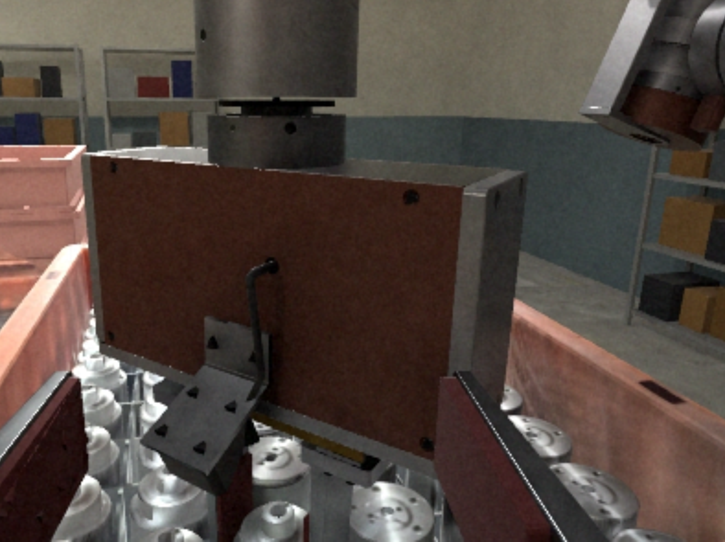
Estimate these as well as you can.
forward reach from the fingertips to point (214, 8) (centimetres) = 7.0
forward reach from the fingertips to point (681, 458) (centimetres) = 10.9
forward reach from the fingertips to point (181, 517) (centimetres) = 11.3
Own-frame vertical gripper shift toward point (181, 517) = down
Wrist camera up/down from the gripper axis toward point (681, 458) = down
point (181, 517) left/right of gripper = left
